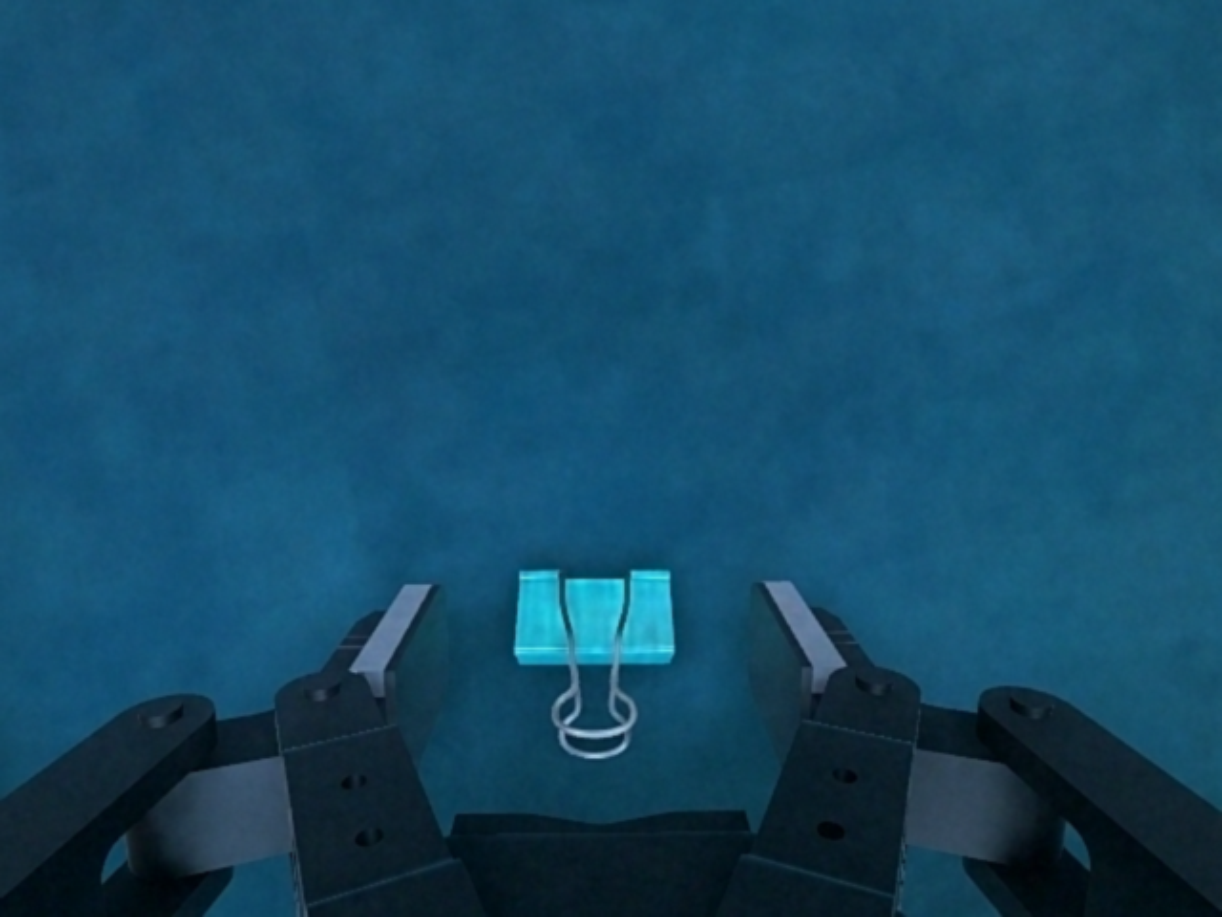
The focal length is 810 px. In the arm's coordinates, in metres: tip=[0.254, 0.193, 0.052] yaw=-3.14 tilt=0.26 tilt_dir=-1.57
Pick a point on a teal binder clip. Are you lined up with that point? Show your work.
Teal binder clip: pixel (625, 610)
Going straight down, the gripper lands at: (599, 627)
Gap right in the picture ~ 0.005 m
Gap up in the picture ~ 0.003 m
Picture right, in the arm's axes = (cos(yaw), sin(yaw)) = (cos(-3.14), sin(-3.14)) = (-1.000, -0.002)
Picture up, in the arm's axes = (-sin(yaw), cos(yaw)) = (0.002, -1.000)
Move = gap right * picture right + gap up * picture up = 0.005 * (-1.000, -0.002) + 0.003 * (0.002, -1.000) = (-0.005, -0.003) m
Goal = tip + move = (0.254, 0.193) + (-0.005, -0.003) = (0.249, 0.190) m
Distance to move = sqrt((-0.005)**2 + (-0.003)**2) = 0.006 m
Lined up (within 0.02 m)? 0.006 < 0.02, so yes
